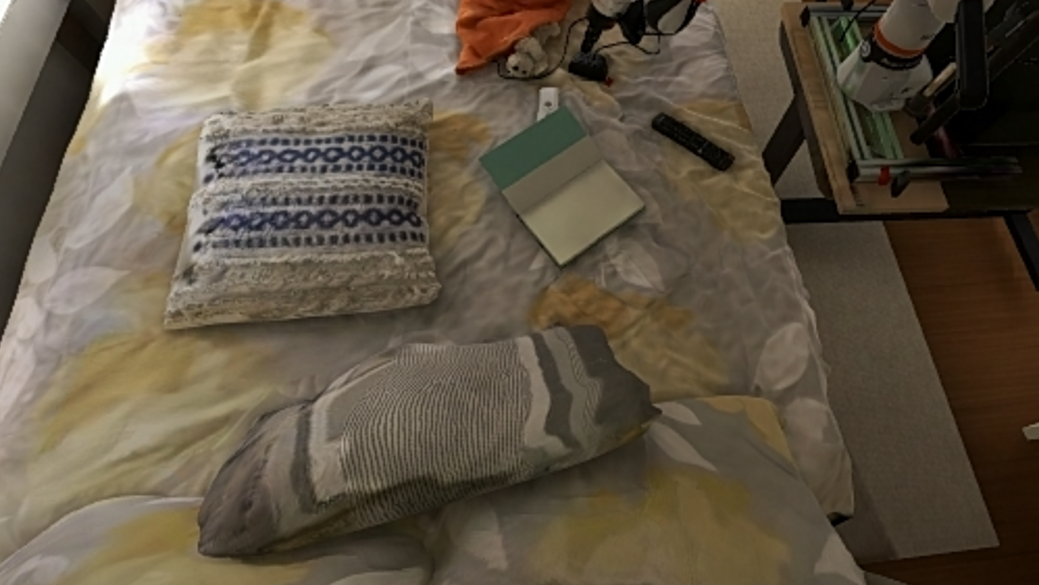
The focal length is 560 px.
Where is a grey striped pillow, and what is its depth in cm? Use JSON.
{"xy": [448, 409], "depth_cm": 86.9}
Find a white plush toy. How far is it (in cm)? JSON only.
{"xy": [531, 65], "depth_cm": 138.1}
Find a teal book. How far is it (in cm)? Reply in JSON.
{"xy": [561, 175], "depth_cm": 124.9}
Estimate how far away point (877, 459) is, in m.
1.72
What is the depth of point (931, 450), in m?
1.74
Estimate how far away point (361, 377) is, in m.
0.92
